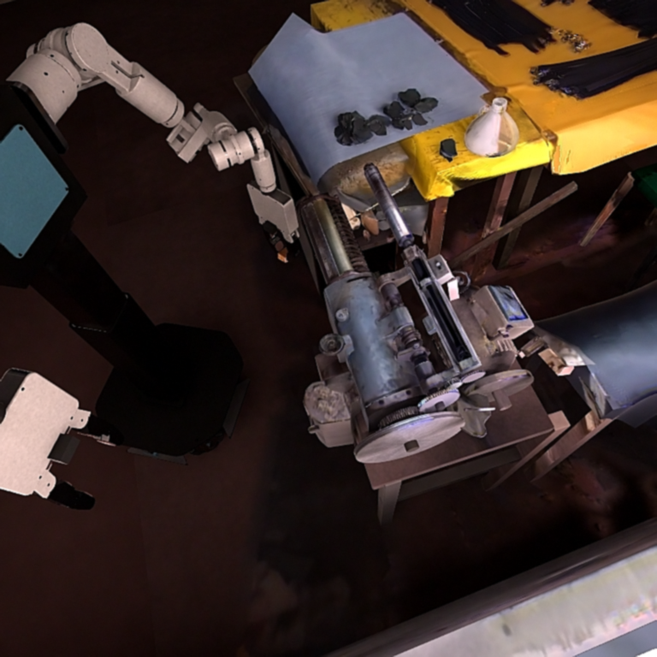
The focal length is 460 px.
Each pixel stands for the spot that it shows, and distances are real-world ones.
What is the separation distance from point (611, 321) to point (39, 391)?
1235 millimetres

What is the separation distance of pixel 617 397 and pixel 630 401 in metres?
0.027

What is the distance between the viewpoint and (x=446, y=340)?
0.910 metres

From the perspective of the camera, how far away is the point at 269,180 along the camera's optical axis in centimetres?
125.5

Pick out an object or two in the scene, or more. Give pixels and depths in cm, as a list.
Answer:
- pale blue sheet [311, 103]: 163.6 cm
- black streaky strip [492, 26]: 179.6 cm

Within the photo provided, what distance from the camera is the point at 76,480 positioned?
1.881m

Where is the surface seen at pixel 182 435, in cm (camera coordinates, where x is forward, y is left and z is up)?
(166.8, 52.9, -38.6)

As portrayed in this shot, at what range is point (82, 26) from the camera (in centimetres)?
105.3

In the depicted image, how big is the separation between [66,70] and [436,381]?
1071mm

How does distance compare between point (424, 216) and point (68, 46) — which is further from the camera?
point (424, 216)

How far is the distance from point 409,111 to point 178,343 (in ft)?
4.056

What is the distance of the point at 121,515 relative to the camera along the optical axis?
179.2cm

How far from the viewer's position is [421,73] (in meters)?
1.696

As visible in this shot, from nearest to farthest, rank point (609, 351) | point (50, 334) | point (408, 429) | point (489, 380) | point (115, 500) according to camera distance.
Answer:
1. point (408, 429)
2. point (489, 380)
3. point (609, 351)
4. point (115, 500)
5. point (50, 334)

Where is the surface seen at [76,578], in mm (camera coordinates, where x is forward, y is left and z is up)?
(1690, 926, -920)

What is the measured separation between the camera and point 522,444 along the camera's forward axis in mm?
1253

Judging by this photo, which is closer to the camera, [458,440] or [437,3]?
[458,440]

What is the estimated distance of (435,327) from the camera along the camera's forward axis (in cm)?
91.3
